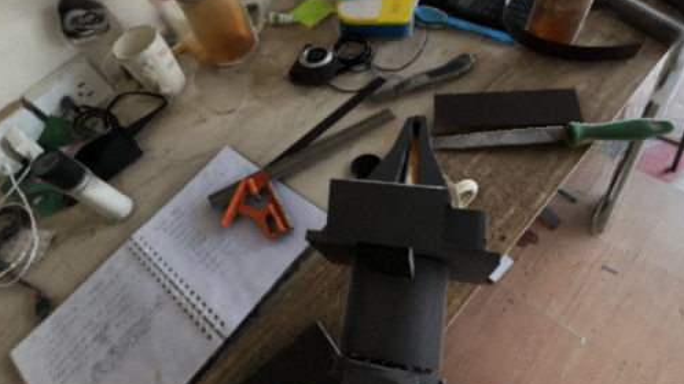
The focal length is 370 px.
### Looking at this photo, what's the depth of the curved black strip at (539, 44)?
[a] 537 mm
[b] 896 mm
a

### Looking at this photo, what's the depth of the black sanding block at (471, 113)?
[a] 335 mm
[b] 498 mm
b

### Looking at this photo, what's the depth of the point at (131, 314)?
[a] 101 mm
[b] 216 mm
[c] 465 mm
c

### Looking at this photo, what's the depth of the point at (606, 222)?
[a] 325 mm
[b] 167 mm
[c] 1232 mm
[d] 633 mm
c

